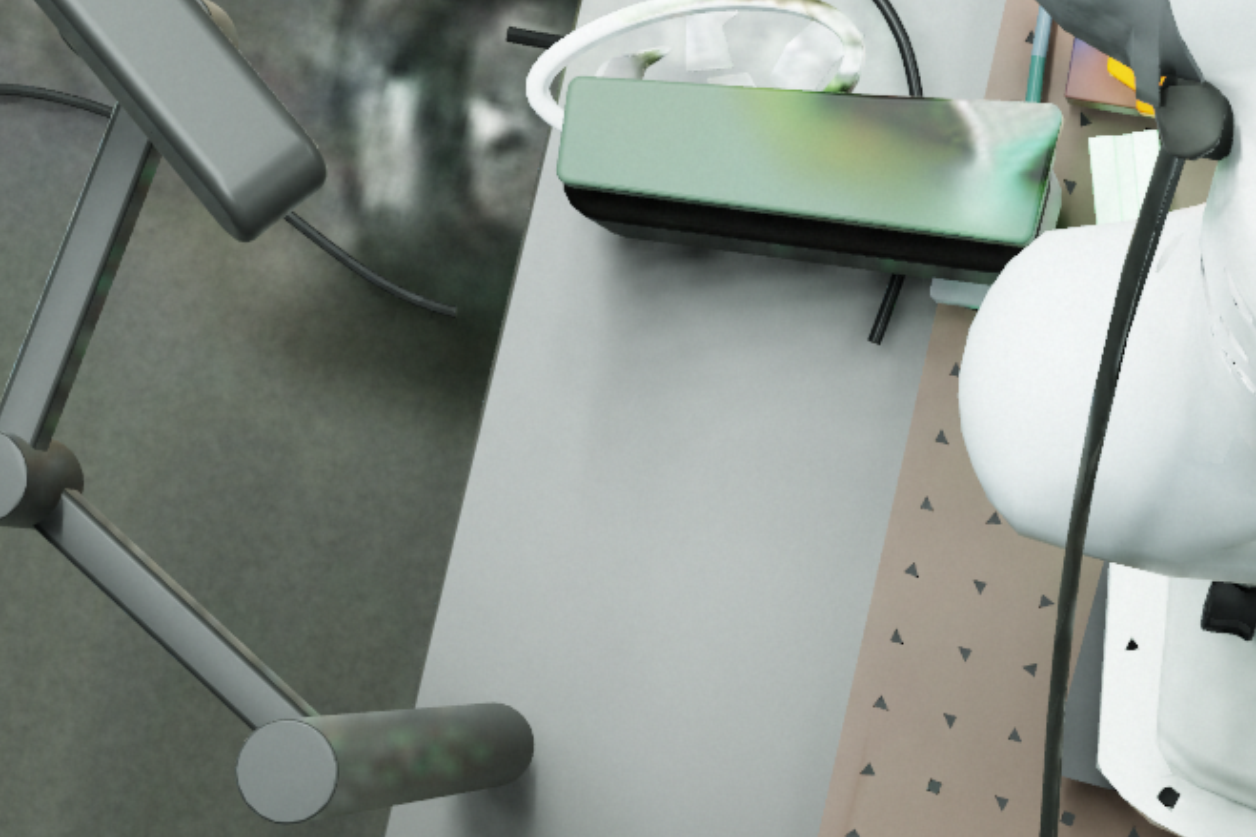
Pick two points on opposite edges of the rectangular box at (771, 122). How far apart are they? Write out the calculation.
Real span ≈ 19.3 cm
Endpoints: (526, 89), (1053, 161)
Span in the image = √((1053 − 526)² + (161 − 89)²) = 532 px
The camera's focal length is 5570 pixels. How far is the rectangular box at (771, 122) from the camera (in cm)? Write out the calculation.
Depth = focal length × real span ÷ span in the image = 5570 × 19.3 ÷ 532 = 202.1 cm
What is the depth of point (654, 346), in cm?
210.6
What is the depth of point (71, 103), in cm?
289.0
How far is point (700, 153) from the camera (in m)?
1.974
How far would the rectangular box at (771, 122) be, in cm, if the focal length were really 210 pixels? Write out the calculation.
Depth = focal length × real span ÷ span in the image = 210 × 19.3 ÷ 532 = 7.6 cm
